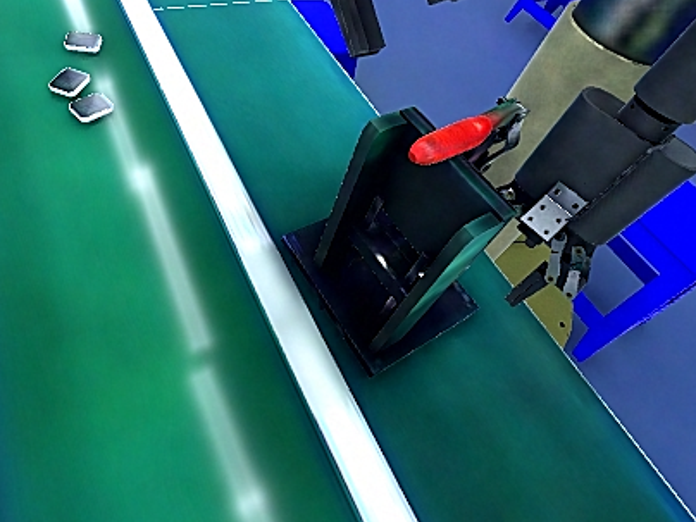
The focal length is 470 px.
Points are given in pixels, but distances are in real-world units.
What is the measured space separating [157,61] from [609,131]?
1.960ft

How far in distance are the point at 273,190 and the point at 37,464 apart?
1.183 ft

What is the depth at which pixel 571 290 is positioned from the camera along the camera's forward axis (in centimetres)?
44.8

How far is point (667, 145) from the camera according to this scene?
0.36m

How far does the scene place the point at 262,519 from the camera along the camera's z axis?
0.40m

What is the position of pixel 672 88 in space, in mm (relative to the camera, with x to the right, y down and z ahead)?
(214, -118, 320)

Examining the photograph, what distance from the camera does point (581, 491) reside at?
0.49 meters

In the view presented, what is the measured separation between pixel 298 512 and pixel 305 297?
0.649 ft

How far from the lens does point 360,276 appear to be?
53.2 centimetres

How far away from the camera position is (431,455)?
18.48 inches

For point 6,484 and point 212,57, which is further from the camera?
point 212,57

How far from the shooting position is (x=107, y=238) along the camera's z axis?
48.7 centimetres

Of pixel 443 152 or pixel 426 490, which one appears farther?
pixel 426 490

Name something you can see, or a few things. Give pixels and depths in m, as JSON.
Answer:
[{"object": "black press fixture", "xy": [412, 197], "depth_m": 0.389}, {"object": "green conveyor belt", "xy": [188, 407], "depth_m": 0.429}]

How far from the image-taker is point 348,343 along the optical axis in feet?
1.62

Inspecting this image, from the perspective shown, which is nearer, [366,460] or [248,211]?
[366,460]

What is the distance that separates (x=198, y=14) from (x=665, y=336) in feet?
5.56

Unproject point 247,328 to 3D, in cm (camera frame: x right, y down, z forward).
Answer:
(-10.7, 6.5, 48.1)
